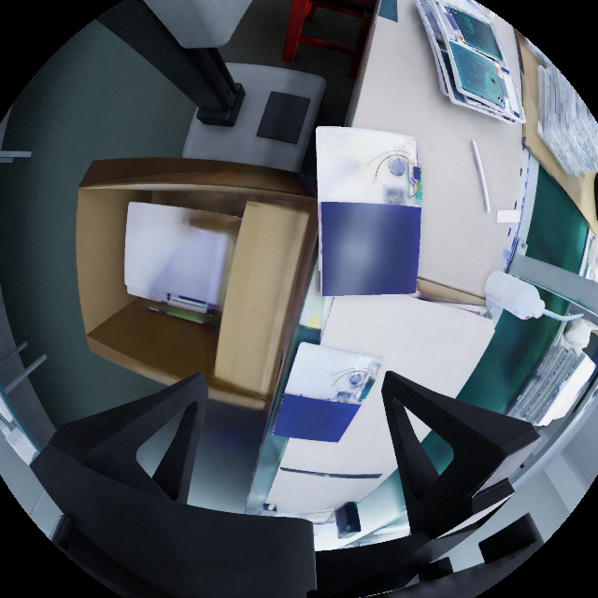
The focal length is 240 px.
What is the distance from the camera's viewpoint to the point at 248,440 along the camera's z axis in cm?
155.5

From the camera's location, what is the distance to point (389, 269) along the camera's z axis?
324 millimetres

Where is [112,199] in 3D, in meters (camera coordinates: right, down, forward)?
(-0.517, -0.276, 0.480)

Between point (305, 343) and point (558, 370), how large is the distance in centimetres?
76.7

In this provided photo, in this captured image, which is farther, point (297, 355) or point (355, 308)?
point (297, 355)

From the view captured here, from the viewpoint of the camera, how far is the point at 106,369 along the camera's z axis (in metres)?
1.326

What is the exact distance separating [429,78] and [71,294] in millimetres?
2005

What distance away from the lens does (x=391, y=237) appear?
0.309 meters

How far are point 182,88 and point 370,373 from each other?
2.722 ft

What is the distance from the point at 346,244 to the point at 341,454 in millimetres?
497

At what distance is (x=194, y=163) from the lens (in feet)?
1.249

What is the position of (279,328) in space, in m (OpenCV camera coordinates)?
(-0.037, 0.057, 0.462)

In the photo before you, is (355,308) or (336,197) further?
(355,308)

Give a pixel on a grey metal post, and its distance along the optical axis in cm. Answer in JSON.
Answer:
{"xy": [562, 280], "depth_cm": 21.7}

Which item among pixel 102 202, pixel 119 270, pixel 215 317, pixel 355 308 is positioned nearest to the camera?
pixel 355 308

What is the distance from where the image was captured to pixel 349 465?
524 millimetres

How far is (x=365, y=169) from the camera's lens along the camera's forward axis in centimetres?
28.5

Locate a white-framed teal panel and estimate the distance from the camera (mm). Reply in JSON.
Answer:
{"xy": [462, 83], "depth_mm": 180}

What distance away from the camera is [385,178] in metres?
0.289
